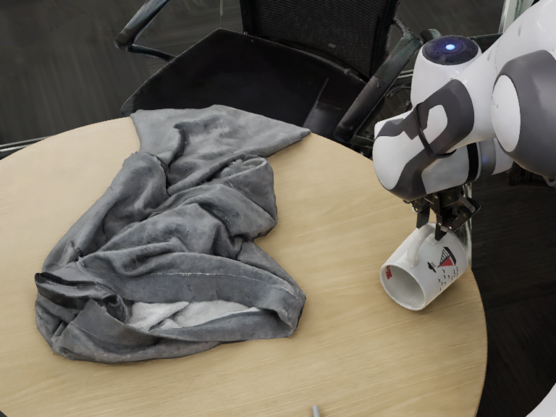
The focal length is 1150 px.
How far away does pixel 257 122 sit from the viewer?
2.008 metres

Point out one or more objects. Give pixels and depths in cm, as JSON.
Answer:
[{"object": "white mug", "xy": [424, 262], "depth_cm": 167.5}, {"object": "grey cloth", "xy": [137, 255], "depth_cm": 169.3}]

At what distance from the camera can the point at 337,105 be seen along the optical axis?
2.454 meters

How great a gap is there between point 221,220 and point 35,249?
0.987 ft

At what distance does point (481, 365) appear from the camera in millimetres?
1655

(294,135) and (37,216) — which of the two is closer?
(37,216)

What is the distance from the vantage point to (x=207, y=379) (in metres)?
1.627

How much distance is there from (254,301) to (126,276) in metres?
0.194

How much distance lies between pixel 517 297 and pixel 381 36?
0.742 meters

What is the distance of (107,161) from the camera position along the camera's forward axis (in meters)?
1.943

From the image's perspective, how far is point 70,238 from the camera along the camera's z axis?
1737 millimetres

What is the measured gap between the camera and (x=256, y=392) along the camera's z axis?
1.613 meters

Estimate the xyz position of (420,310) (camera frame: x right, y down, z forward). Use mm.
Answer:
(215, 154, 1725)

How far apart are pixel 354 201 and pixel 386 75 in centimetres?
50.0

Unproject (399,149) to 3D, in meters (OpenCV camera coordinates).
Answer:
(0.141, -0.069, 1.331)

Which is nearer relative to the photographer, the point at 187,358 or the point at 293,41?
the point at 187,358

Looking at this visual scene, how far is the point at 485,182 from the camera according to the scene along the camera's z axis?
305.0 centimetres

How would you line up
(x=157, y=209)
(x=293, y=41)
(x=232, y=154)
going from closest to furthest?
1. (x=157, y=209)
2. (x=232, y=154)
3. (x=293, y=41)
